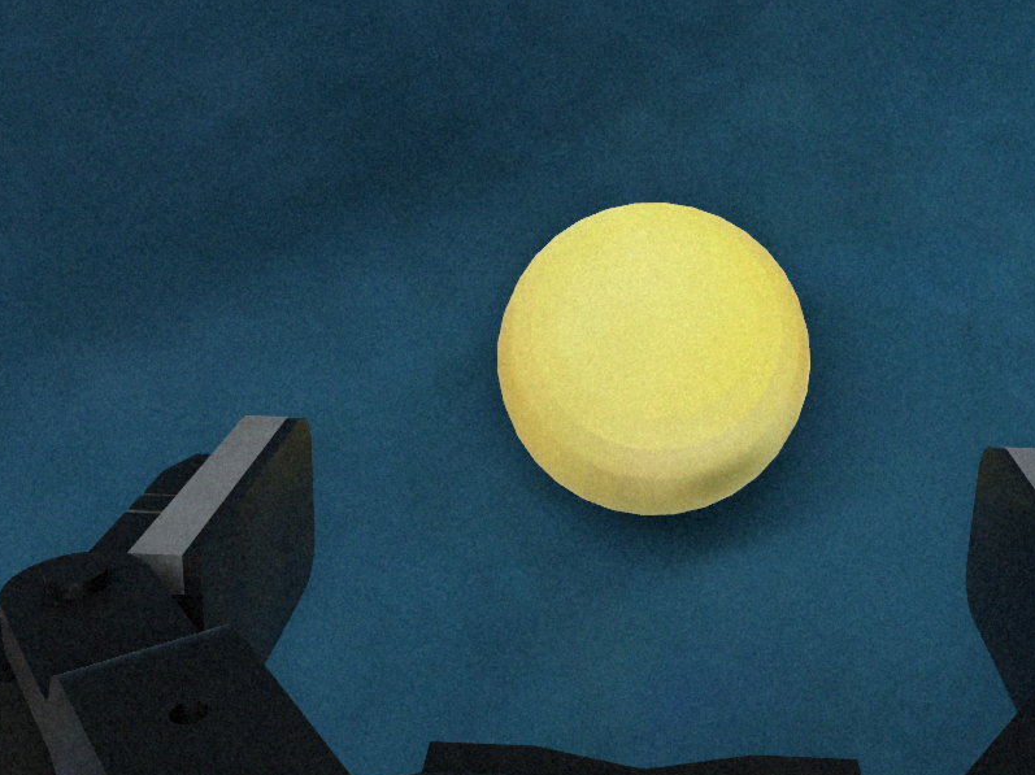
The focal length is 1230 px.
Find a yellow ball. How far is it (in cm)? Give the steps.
Pixel: (686, 307)
Edge pixels: (497, 358), (810, 358)
Span in pixels = 810 - 497 = 313 px
Real span ≈ 4.9 cm
Depth = focal length * real span / span in pixels = 1230 * 4.9 / 313 = 19.3 cm
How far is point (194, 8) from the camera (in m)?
0.254
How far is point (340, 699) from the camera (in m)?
0.210
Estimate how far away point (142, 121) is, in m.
0.245
